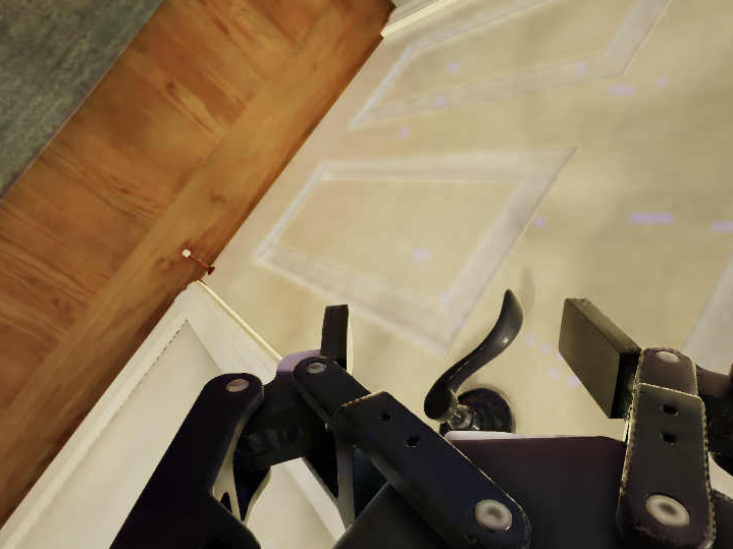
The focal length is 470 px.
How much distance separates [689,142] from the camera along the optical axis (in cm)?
38.7

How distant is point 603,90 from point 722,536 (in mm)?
527

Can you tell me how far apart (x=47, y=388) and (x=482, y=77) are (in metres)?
1.066

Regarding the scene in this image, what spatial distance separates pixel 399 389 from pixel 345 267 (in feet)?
0.827

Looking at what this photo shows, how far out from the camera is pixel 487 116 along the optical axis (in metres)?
0.634

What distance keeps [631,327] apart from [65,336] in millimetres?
1082

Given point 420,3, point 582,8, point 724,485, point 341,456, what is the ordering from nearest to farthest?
point 341,456, point 724,485, point 582,8, point 420,3

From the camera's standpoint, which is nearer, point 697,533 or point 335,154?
point 697,533

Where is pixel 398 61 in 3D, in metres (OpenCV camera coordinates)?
(0.070, -0.477, 1.048)

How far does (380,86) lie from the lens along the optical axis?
1.036 m

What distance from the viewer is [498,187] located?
0.528 meters

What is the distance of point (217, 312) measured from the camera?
0.890m

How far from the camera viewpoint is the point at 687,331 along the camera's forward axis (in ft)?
0.999

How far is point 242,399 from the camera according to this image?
0.105 metres

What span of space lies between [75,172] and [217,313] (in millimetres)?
436

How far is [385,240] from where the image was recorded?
63.0 centimetres

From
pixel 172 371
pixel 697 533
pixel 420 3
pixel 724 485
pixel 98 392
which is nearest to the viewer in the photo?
pixel 697 533

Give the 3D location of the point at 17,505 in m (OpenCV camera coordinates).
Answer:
(-0.761, 0.505, 1.024)

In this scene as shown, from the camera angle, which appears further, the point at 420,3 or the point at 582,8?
the point at 420,3

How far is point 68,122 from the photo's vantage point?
37.18 inches

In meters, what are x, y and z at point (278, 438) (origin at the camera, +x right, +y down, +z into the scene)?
(-0.021, 0.039, 0.112)

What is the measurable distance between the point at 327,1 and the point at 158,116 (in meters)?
0.512

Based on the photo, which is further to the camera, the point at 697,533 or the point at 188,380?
the point at 188,380
